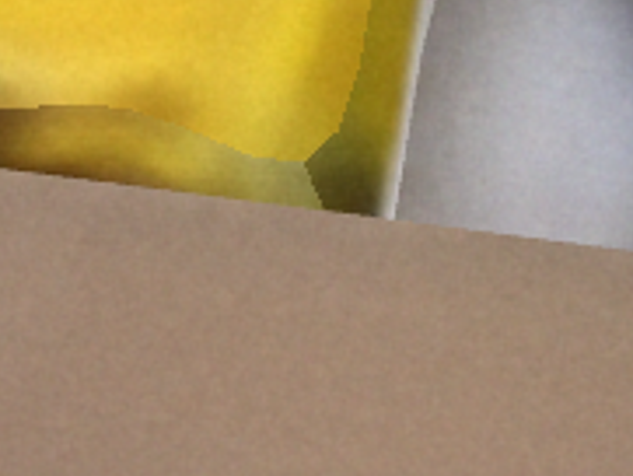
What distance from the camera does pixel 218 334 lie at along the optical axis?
0.480 meters

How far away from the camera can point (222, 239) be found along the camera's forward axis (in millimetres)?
485

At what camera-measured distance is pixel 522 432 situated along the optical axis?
475mm

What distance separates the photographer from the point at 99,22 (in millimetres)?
514

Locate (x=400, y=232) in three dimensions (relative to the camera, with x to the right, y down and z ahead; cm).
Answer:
(0.6, 0.0, 48.6)

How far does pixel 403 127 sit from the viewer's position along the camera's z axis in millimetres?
522

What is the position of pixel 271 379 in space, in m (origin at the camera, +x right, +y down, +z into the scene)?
(-0.003, 0.011, 0.478)

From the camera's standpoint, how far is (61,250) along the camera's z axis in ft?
1.589

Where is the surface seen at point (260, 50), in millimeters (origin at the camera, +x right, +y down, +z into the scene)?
(-5, -15, 513)

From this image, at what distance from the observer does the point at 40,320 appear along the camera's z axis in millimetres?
481

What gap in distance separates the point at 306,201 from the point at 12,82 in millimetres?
26

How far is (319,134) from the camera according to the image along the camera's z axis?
509 millimetres

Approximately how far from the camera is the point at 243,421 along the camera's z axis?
0.476m
